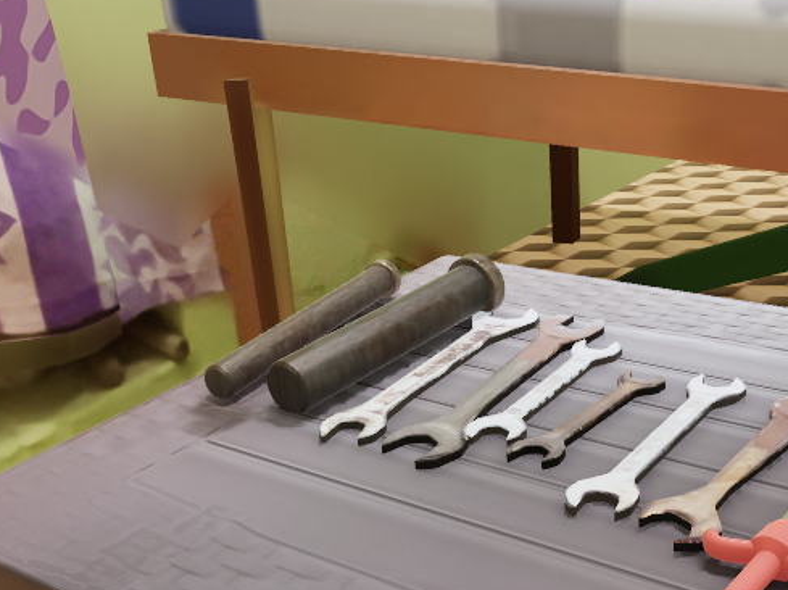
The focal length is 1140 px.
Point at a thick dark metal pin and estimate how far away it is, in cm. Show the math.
Position in the image: (356, 355)
Edges: (373, 311), (398, 357)
Apparent size = √((398 - 373)² + (357 - 311)²) = 52 px
Physical size ≈ 2.9 cm
Distance from the camera = focal length · physical size / apparent size = 1140 · 2.9 / 52 = 63.6 cm
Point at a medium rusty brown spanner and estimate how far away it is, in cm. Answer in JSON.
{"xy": [753, 460], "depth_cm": 51.2}
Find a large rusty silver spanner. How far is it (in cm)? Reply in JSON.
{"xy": [435, 371], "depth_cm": 62.8}
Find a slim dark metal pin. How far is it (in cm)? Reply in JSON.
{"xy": [294, 339], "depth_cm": 66.1}
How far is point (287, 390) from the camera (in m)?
0.594
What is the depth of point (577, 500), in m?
0.491
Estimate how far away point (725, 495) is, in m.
0.490
